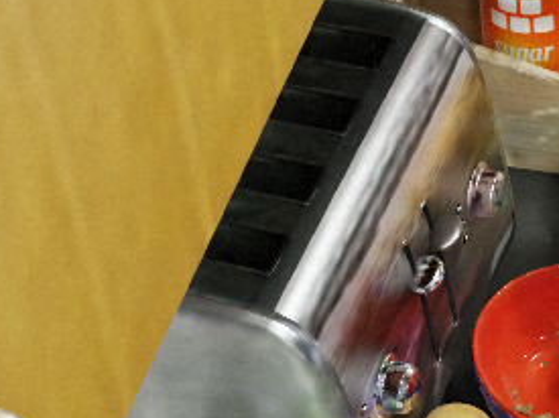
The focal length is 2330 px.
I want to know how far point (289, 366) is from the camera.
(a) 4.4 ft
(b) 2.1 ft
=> a
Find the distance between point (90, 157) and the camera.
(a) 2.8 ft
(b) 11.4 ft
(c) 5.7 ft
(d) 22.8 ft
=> a
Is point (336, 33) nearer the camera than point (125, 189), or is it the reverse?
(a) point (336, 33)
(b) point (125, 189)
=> b
